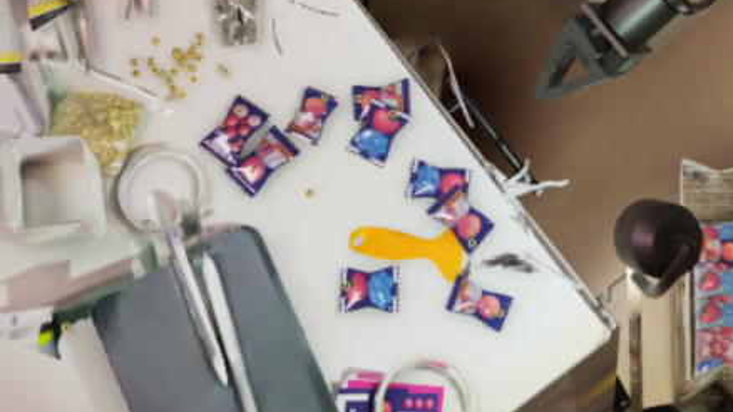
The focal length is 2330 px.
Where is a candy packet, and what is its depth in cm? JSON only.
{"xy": [379, 133], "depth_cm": 223.3}
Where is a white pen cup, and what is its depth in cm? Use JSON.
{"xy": [47, 211], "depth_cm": 222.6}
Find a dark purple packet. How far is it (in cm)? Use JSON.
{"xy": [253, 181], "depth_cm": 222.3}
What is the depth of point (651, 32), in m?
2.23
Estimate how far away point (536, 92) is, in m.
2.24
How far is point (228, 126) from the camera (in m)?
2.24
